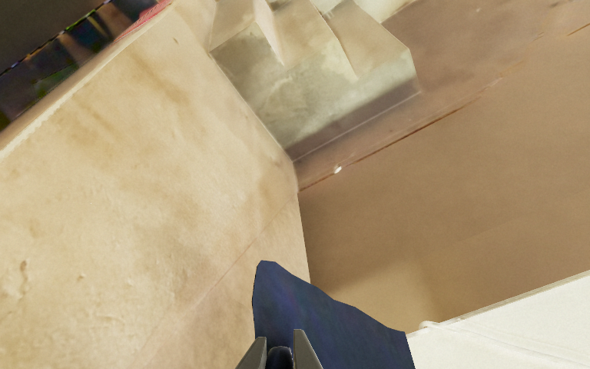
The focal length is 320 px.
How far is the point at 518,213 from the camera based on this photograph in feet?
3.47

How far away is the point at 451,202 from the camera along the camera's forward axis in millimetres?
1209

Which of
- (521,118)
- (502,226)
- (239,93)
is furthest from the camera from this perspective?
(239,93)

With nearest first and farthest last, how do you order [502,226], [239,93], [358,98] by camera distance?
[502,226], [239,93], [358,98]

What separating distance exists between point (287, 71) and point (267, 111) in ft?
0.78

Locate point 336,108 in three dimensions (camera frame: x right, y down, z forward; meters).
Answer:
(0.226, -0.421, 1.735)

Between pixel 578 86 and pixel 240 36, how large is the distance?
1.42 m

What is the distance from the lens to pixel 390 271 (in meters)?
1.16

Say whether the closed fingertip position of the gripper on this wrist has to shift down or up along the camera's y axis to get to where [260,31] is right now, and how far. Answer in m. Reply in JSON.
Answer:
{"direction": "up", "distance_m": 0.751}

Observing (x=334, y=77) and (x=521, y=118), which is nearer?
(x=521, y=118)

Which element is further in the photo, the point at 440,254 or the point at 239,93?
the point at 239,93

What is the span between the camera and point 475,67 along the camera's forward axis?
1.63 meters

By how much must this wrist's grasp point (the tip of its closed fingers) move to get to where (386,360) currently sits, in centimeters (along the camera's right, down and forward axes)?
(4.8, 2.8, 4.2)

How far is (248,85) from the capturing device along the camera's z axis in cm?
158.5

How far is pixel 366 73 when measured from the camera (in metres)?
1.63

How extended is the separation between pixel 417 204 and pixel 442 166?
0.699 ft

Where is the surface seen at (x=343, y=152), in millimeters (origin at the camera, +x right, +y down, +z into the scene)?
(265, -176, 1741)

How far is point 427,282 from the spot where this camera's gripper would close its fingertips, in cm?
109.3

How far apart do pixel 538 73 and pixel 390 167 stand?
755mm

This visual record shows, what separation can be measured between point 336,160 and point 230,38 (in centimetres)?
80.0

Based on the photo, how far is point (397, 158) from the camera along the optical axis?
1501 millimetres

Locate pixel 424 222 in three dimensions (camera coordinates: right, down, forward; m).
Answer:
(0.498, 0.146, 1.213)

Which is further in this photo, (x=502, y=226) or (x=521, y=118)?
(x=521, y=118)

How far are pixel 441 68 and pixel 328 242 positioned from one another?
1.20m

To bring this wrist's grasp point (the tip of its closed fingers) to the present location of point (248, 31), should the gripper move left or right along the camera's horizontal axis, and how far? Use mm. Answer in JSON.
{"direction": "left", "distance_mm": 205}

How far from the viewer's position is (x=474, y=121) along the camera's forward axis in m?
1.41

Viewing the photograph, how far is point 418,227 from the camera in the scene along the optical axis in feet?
3.98
